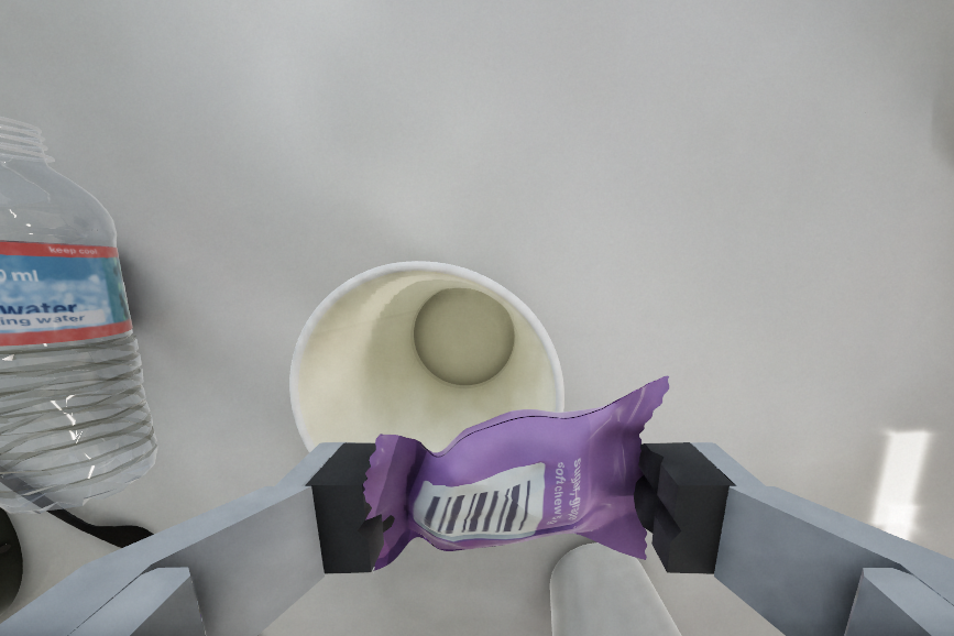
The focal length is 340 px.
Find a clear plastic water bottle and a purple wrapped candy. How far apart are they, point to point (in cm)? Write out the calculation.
Clear plastic water bottle: pixel (2, 346), depth ≈ 15.8 cm
Purple wrapped candy: pixel (496, 461), depth ≈ 6.0 cm
Offset across the image ≈ 23.1 cm
Depth offset = 15.8 − 6.0 = 9.8 cm
Distance = √(offset across the image² + depth offset²) = √(23.1² + 9.8²) = 25.1 cm
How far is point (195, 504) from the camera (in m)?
0.247
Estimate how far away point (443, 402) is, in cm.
19.2
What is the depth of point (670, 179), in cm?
19.8
